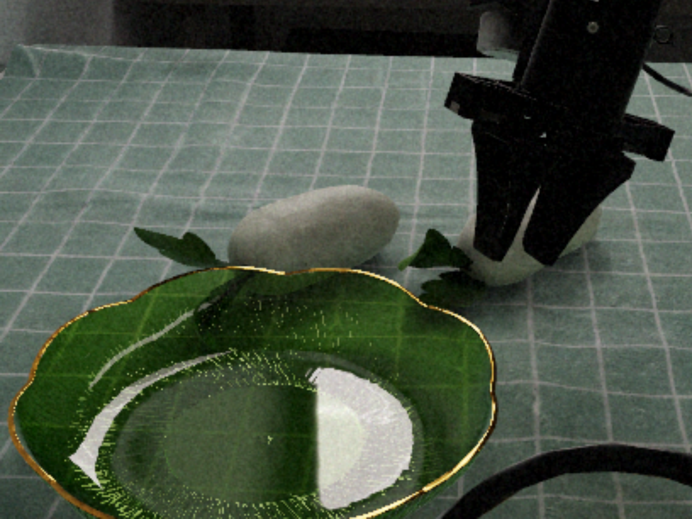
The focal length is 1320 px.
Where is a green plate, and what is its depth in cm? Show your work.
Position in the image: (372, 441)
Edge pixels: (16, 392), (494, 392)
Apparent size = 494 - 16 = 478 px
Real size ~ 24.6 cm
Distance = focal length * real size / apparent size = 1320 * 24.6 / 478 = 67.9 cm
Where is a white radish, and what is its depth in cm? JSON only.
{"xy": [294, 239], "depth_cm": 80.9}
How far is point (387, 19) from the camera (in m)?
2.067
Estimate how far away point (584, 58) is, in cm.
66.9
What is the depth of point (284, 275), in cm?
78.1
